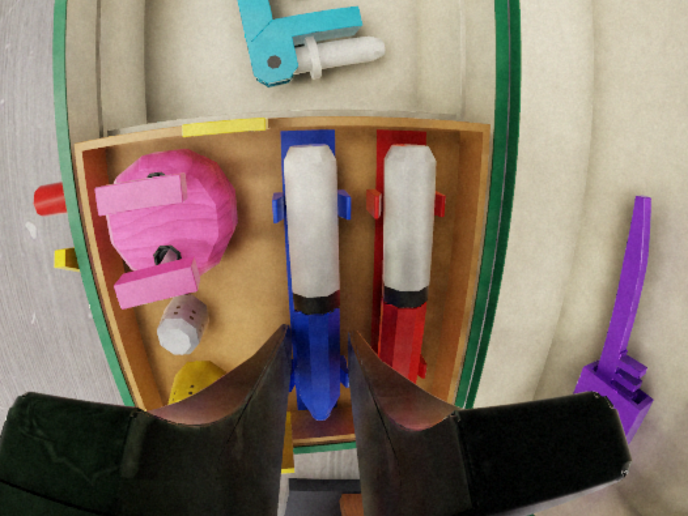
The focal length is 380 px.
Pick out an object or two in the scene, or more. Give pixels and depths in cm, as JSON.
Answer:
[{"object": "clamp", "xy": [292, 32], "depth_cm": 14.4}, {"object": "blue tapered cylinder", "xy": [317, 397], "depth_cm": 14.5}, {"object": "white cap", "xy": [399, 248], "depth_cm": 13.0}, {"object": "thimble", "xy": [192, 323], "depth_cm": 12.7}]

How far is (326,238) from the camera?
12.4 centimetres

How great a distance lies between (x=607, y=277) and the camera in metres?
0.12

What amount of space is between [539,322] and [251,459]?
13.0cm

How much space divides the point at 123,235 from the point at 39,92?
0.454 ft

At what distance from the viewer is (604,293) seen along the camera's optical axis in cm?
12.7

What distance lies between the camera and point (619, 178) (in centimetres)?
11.5

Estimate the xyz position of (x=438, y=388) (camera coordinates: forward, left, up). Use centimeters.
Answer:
(16.8, -4.5, -6.2)

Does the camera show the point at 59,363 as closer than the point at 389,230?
No

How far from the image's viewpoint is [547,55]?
0.11m

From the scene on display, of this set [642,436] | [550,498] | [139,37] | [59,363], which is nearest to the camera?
[550,498]

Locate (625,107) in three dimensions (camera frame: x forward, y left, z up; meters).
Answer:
(0.105, -0.104, 0.057)

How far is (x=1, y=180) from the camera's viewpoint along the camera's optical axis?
16.1cm

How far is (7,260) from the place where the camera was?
17.7 centimetres

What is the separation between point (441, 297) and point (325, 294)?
0.185ft

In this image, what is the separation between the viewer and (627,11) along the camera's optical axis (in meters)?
0.09

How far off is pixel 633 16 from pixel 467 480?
157 mm

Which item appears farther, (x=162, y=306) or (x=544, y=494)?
(x=162, y=306)
